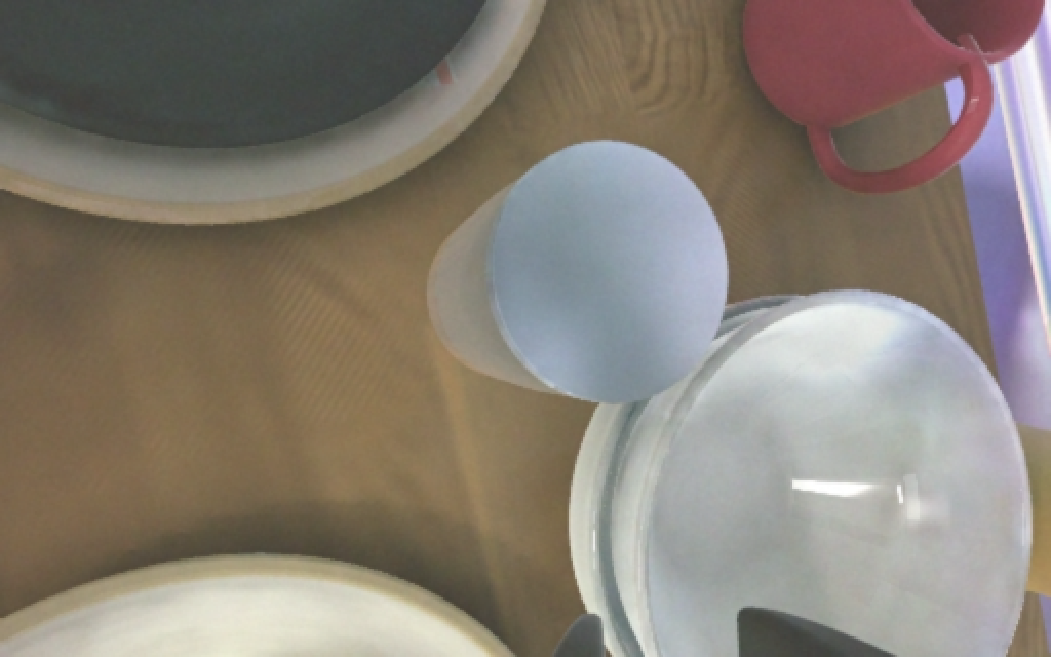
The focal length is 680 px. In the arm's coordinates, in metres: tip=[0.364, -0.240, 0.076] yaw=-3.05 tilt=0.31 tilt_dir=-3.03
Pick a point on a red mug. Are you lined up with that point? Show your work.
Red mug: pixel (824, 52)
Going straight down, the gripper lands at: (495, 502)
Offset right in the picture ≈ 0.129 m
Offset up in the picture ≈ 0.171 m
Picture right, in the arm's axes = (cos(yaw), sin(yaw)) = (cos(-3.05), sin(-3.05)) = (-0.996, -0.091)
Picture up, in the arm's axes = (-sin(yaw), cos(yaw)) = (0.091, -0.996)
Move = offset right × picture right + offset up × picture up = 0.129 × (-0.996, -0.091) + 0.171 × (0.091, -0.996) = (-0.113, -0.182) m
Goal = tip + move = (0.364, -0.240) + (-0.113, -0.182) = (0.251, -0.422) m
Length of the move = √((-0.113)² + (-0.182)²) = 0.214 m
Lined up (within 0.02 m)? 0.214 ≥ 0.02, so no
